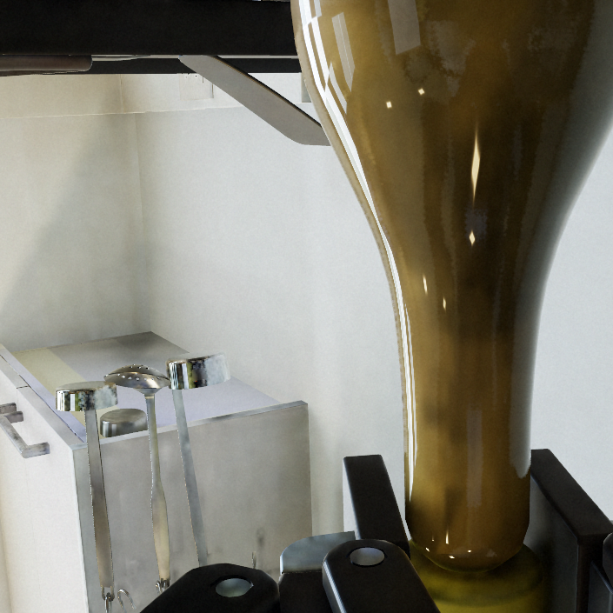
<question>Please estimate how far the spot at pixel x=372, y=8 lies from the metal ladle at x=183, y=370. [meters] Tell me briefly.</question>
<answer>About 0.938 m.</answer>
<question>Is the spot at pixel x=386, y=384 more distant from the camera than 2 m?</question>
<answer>no</answer>
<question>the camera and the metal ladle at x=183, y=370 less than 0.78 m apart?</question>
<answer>no</answer>
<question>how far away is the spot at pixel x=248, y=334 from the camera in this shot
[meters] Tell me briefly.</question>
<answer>Close to 1.389 m.</answer>
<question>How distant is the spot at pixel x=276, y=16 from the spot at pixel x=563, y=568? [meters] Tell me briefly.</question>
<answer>approx 0.466 m</answer>
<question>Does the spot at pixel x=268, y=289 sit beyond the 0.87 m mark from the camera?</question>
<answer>yes</answer>
